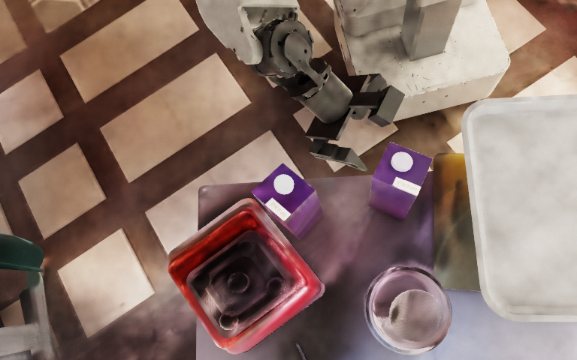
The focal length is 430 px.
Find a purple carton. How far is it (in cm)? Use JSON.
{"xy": [400, 185], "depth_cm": 67.0}
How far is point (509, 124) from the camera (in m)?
0.72
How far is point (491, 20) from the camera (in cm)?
146.9
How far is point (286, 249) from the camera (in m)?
0.73
